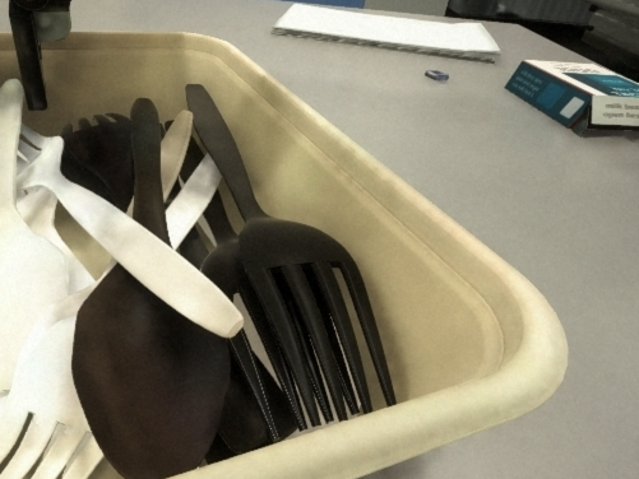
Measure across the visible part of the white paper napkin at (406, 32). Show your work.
True size ≈ 21.5 cm
Edges: (280, 17), (497, 44)
Size in the image = √((497 - 280)² + (44 - 17)²) = 219 px
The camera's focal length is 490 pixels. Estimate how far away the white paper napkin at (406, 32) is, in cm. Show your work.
Distance from the camera = focal length · true size / size in the image = 490 · 21.5 / 219 = 48.1 cm
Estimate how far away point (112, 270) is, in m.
0.123
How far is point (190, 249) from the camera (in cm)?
15.9
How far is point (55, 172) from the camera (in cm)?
15.4
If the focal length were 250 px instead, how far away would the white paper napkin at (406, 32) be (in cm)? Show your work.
Distance from the camera = focal length · true size / size in the image = 250 · 21.5 / 219 = 24.5 cm
